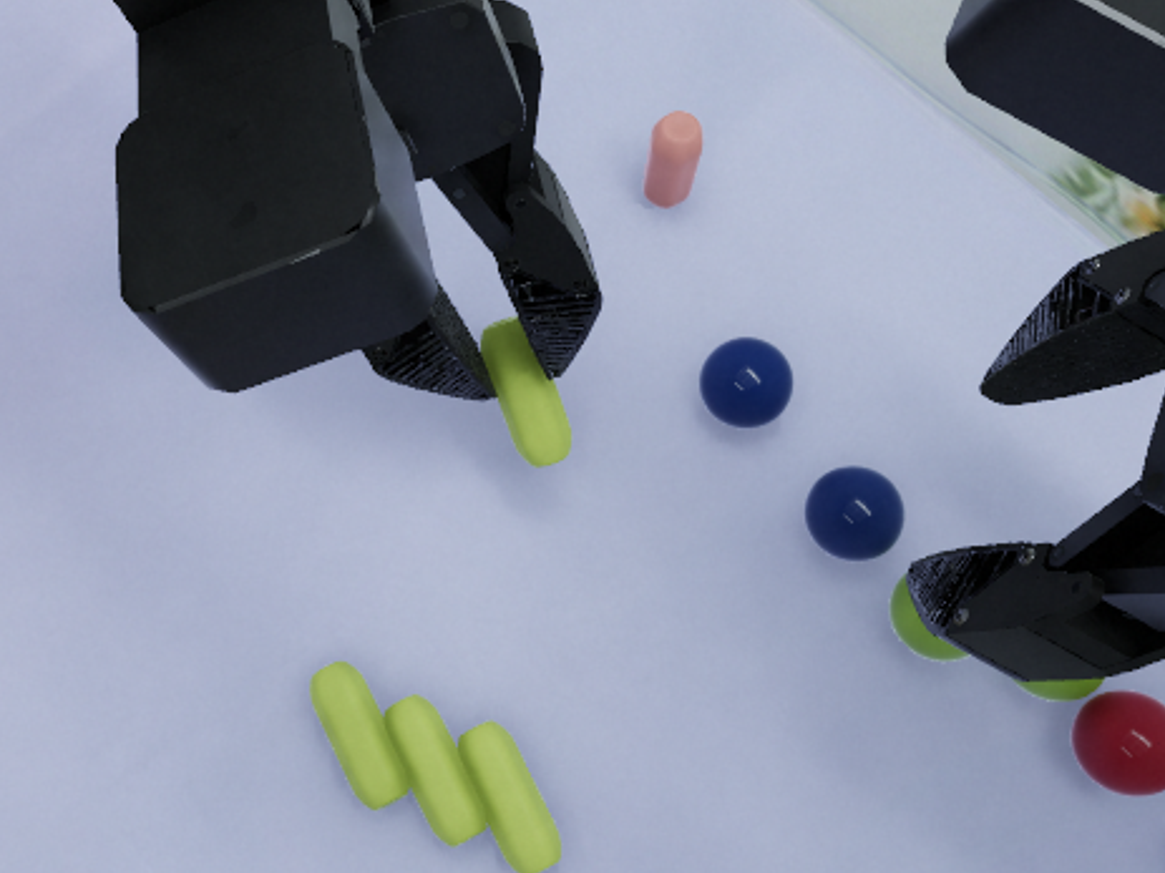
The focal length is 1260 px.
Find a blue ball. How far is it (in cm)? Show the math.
Position in the image: (854, 519)
Edge pixels: (803, 513), (905, 513)
Size in pixels = 905 - 803 = 102 px
True size ≈ 3.4 cm
Distance = focal length * true size / size in pixels = 1260 * 3.4 / 102 = 42.0 cm
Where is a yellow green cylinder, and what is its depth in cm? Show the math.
Position in the image: (534, 436)
Edge pixels: (501, 319), (552, 464)
Size in pixels = sqrt((552 - 501)^2 + (464 - 319)^2) = 154 px
True size ≈ 5.3 cm
Distance = focal length * true size / size in pixels = 1260 * 5.3 / 154 = 43.4 cm
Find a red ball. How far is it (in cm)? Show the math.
Position in the image: (1148, 763)
Edge pixels: (1113, 792), (1146, 694)
Size in pixels = sqrt((1146 - 1113)^2 + (792 - 694)^2) = 103 px
True size ≈ 3.4 cm
Distance = focal length * true size / size in pixels = 1260 * 3.4 / 103 = 41.6 cm
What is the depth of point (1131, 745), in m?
0.41
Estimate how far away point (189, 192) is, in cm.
21.0
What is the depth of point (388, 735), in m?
0.44
